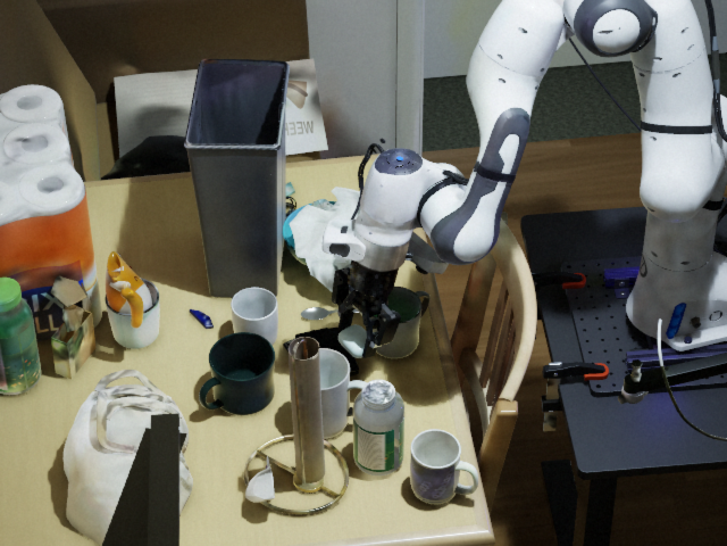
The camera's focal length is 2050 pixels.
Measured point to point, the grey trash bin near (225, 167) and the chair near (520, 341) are 1.8 feet apart.
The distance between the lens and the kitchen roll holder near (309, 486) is 10.4 feet.
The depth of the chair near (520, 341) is 10.7 feet.
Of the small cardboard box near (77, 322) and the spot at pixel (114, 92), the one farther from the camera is the spot at pixel (114, 92).
